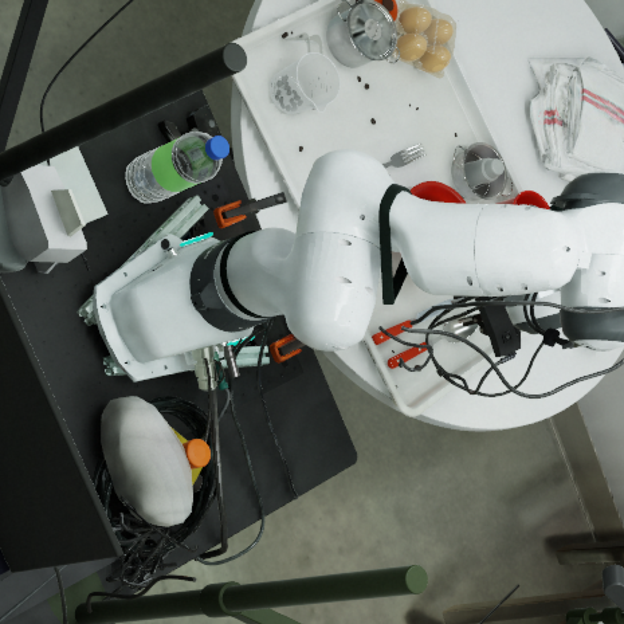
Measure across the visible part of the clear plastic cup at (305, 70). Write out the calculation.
Actual size ≈ 11.9 cm
Edge pixels: (305, 32), (305, 109)
Size in the image = 109 - 32 = 77 px
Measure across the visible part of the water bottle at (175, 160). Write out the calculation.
Actual size ≈ 6.4 cm
Edge pixels: (167, 143), (188, 187)
Size in the image = √((188 - 167)² + (187 - 143)²) = 49 px
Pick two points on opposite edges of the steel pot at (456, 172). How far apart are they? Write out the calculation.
Actual size ≈ 10.2 cm
Edge pixels: (475, 142), (485, 199)
Size in the image = √((485 - 475)² + (199 - 142)²) = 58 px
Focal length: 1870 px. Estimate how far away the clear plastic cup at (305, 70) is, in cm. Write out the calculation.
Distance = focal length × actual size / size in the image = 1870 × 11.9 / 77 = 289.0 cm
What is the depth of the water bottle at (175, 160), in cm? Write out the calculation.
Distance = focal length × actual size / size in the image = 1870 × 6.4 / 49 = 244.2 cm
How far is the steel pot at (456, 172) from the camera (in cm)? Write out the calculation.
Distance = focal length × actual size / size in the image = 1870 × 10.2 / 58 = 328.9 cm
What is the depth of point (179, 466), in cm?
240.2
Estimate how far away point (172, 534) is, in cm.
250.3
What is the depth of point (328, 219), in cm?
225.0
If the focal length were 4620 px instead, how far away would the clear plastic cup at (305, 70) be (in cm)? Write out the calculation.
Distance = focal length × actual size / size in the image = 4620 × 11.9 / 77 = 714.0 cm
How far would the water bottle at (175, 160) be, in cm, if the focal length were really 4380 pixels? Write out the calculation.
Distance = focal length × actual size / size in the image = 4380 × 6.4 / 49 = 572.1 cm
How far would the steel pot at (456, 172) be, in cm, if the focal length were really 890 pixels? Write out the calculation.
Distance = focal length × actual size / size in the image = 890 × 10.2 / 58 = 156.5 cm
